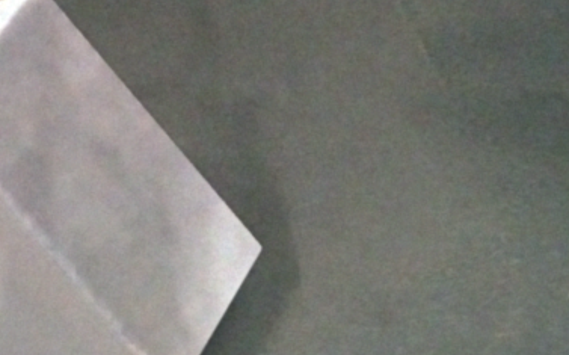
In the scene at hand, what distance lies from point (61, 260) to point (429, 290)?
153mm

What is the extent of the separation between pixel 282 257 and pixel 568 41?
0.165 m

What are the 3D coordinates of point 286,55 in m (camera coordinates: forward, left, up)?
(0.824, -0.001, 0.052)

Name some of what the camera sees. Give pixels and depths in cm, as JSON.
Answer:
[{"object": "white knife block", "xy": [53, 253], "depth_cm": 64.5}]

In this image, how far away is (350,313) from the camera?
723mm

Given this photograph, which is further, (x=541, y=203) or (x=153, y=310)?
(x=541, y=203)

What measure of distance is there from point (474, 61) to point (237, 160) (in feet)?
0.365

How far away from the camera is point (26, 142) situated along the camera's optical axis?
643mm

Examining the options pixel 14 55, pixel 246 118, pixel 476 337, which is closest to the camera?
pixel 14 55

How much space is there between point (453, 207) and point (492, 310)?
0.054 m

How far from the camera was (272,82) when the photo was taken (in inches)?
32.00

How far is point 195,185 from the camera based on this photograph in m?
0.697

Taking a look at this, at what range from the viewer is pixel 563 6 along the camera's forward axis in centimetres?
83.1

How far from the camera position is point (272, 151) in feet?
2.574

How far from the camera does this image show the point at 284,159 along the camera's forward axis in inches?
30.76

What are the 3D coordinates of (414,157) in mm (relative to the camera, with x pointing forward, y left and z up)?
(776, -52, 8)

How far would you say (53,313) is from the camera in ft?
2.192

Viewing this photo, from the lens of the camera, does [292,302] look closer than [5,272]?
No
